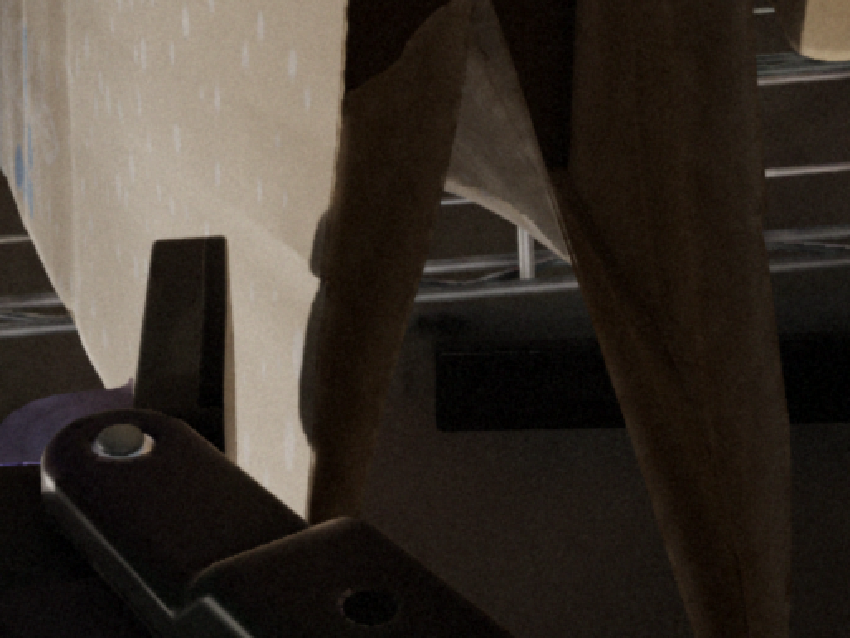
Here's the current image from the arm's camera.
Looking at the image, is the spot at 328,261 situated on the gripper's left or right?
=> left
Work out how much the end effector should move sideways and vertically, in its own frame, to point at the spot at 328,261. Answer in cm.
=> 2.5 cm to the left, then 1.3 cm down
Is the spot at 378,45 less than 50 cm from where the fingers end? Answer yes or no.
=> yes
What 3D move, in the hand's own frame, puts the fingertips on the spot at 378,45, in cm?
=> 0.4 cm to the right, then 7.2 cm down, then 32.8 cm forward
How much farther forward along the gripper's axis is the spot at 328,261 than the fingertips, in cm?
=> 3.5 cm
